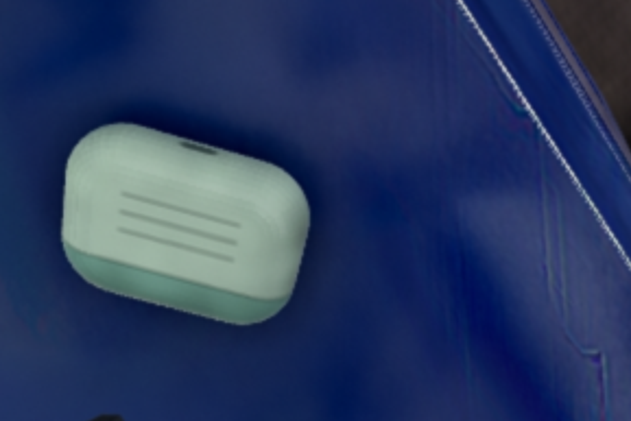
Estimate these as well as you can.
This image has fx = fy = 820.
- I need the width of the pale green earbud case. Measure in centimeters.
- 5.8 centimeters
